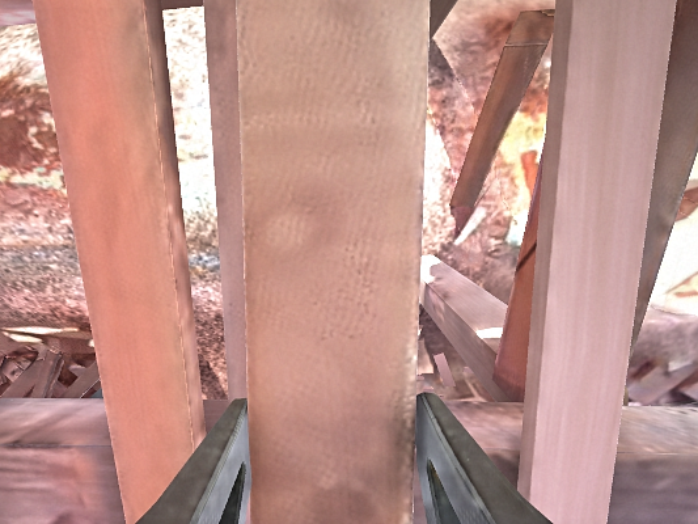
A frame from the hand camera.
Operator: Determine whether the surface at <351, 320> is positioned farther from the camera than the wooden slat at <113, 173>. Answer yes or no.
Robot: No.
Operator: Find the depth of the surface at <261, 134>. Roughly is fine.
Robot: 7 cm.
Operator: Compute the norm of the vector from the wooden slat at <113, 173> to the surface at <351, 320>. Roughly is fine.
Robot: 11 cm.
